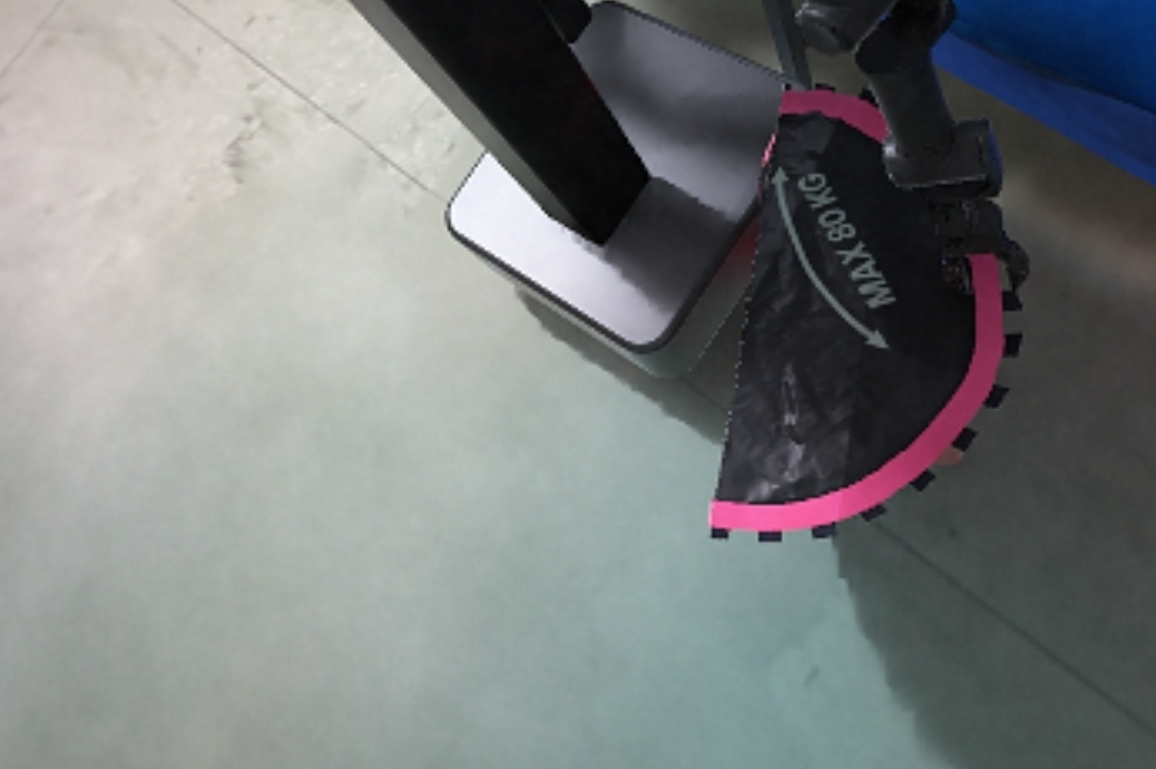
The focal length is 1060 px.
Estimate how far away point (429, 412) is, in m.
2.44
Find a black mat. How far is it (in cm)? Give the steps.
Position in the image: (923, 356)
Opposite edges: (745, 306), (1018, 346)
Size in pixels = sqrt((1018 - 745)**2 + (346 - 306)**2) = 276 px
True size ~ 40.3 cm
Distance = focal length * true size / size in pixels = 1060 * 40.3 / 276 = 154.8 cm
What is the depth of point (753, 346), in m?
1.70
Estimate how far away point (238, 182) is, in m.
2.90
